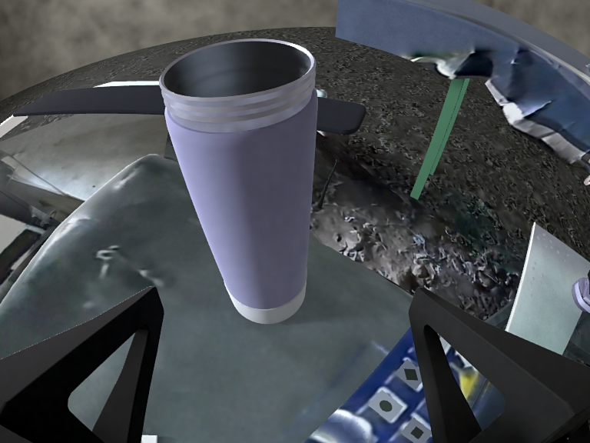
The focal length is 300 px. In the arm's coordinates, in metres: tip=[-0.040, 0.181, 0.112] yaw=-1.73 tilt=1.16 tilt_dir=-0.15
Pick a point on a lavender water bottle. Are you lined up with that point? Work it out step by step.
Lavender water bottle: at (215, 110)
Spot straight below the gripper: (290, 371)
Error right in the picture ~ -0.022 m
Error up in the picture ~ 0.044 m
Picture right, in the arm's axes = (cos(yaw), sin(yaw)) = (cos(-1.73), sin(-1.73)) = (-0.159, -0.987)
Picture up, in the arm's axes = (-sin(yaw), cos(yaw)) = (0.987, -0.159)
Move = error right * picture right + error up * picture up = -0.022 * (-0.159, -0.987) + 0.044 * (0.987, -0.159) = (0.047, 0.015) m
Target = tip + move = (-0.040, 0.181) + (0.047, 0.015) = (0.007, 0.196) m
Distance to move = sqrt(0.047**2 + 0.015**2) = 0.049 m
Lined up (within 0.02 m)? 0.049 >= 0.02, so no
